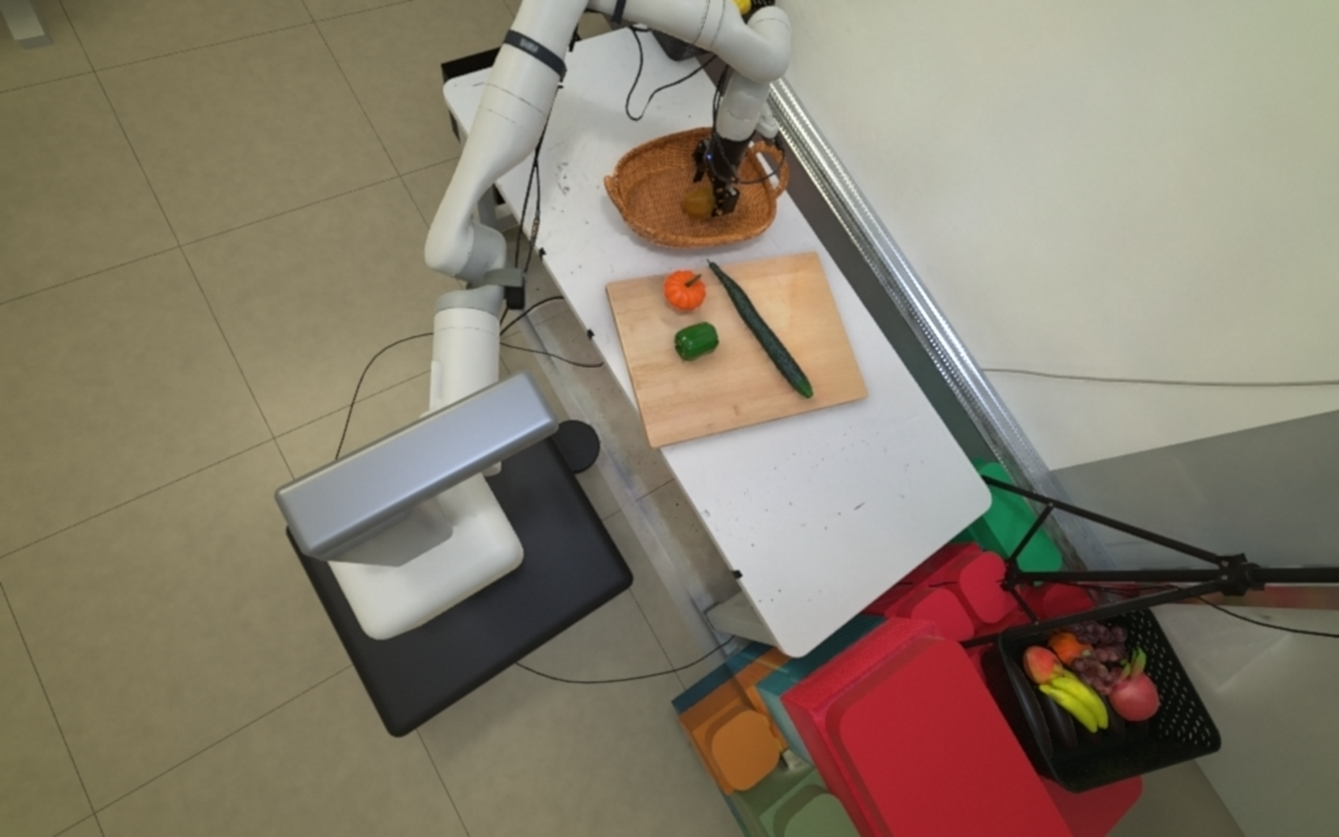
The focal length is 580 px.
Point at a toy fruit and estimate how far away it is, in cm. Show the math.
Position in the image: (1133, 683)
Edge pixels: (1056, 700), (1142, 653)
Span in the image = √((1142 - 1056)² + (700 - 653)²) = 98 px
Actual span ≈ 19.1 cm
Distance from the camera = focal length · actual span / span in the image = 580 · 19.1 / 98 = 113.0 cm
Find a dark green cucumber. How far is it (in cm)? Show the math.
Position in the image: (749, 311)
Edge pixels: (708, 259), (810, 397)
Span in the image = √((810 - 708)² + (397 - 259)²) = 172 px
Actual span ≈ 36.5 cm
Distance from the camera = focal length · actual span / span in the image = 580 · 36.5 / 172 = 123.1 cm
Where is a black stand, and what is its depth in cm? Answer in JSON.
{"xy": [1219, 580], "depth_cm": 88.3}
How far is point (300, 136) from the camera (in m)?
1.729
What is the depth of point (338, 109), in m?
1.779
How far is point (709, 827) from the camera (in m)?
1.484
